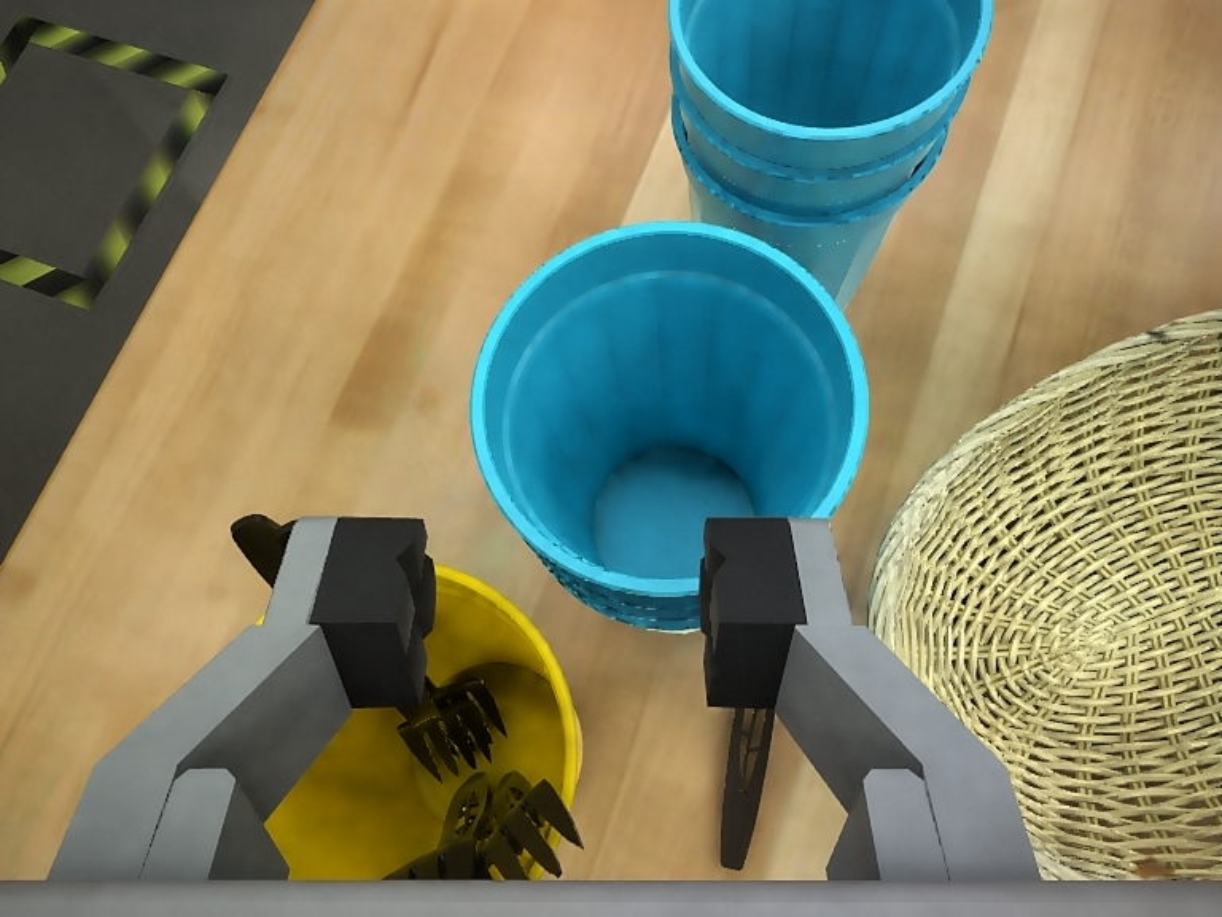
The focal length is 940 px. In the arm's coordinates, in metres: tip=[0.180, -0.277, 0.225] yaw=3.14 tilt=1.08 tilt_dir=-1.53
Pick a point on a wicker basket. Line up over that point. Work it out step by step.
Wicker basket: pixel (923, 655)
Spot straight below the gripper: (646, 667)
Gap right in the picture ≈ 0.090 m
Gap up in the picture ≈ 0.002 m
Picture right, in the arm's axes = (cos(yaw), sin(yaw)) = (cos(3.14), sin(3.14)) = (-1.000, 0.002)
Picture up, in the arm's axes = (-sin(yaw), cos(yaw)) = (-0.002, -1.000)
Move = gap right × picture right + gap up × picture up = 0.090 × (-1.000, 0.002) + 0.002 × (-0.002, -1.000) = (-0.090, -0.002) m
Goal = tip + move = (0.180, -0.277) + (-0.090, -0.002) = (0.090, -0.279) m
Distance to move = √((-0.090)² + (-0.002)²) = 0.090 m
Lined up to begin with (within 0.02 m)? 0.090 ≥ 0.02, so no
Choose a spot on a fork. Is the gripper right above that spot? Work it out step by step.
Fork: pixel (735, 835)
Spot straight below the gripper: (646, 667)
Gap right in the picture ≈ 0.029 m
Gap up in the picture ≈ -0.055 m
Picture right, in the arm's axes = (cos(yaw), sin(yaw)) = (cos(3.14), sin(3.14)) = (-1.000, 0.002)
Picture up, in the arm's axes = (-sin(yaw), cos(yaw)) = (-0.002, -1.000)
Move = gap right × picture right + gap up × picture up = 0.029 × (-1.000, 0.002) + (-0.055) × (-0.002, -1.000) = (-0.029, 0.055) m
Goal = tip + move = (0.180, -0.277) + (-0.029, 0.055) = (0.151, -0.222) m
Distance to move = √((-0.029)² + 0.055²) = 0.062 m
Lined up (within 0.02 m)? 0.062 ≥ 0.02, so no
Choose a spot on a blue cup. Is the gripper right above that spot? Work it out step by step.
Blue cup: pixel (756, 389)
Spot straight below the gripper: (646, 667)
Gap right in the picture ≈ 0.034 m
Gap up in the picture ≈ 0.059 m
Picture right, in the arm's axes = (cos(yaw), sin(yaw)) = (cos(3.14), sin(3.14)) = (-1.000, 0.002)
Picture up, in the arm's axes = (-sin(yaw), cos(yaw)) = (-0.002, -1.000)
Move = gap right × picture right + gap up × picture up = 0.034 × (-1.000, 0.002) + 0.059 × (-0.002, -1.000) = (-0.034, -0.059) m
Goal = tip + move = (0.180, -0.277) + (-0.034, -0.059) = (0.146, -0.336) m
Distance to move = √((-0.034)² + (-0.059)²) = 0.068 m
Lined up (within 0.02 m)? 0.068 ≥ 0.02, so no
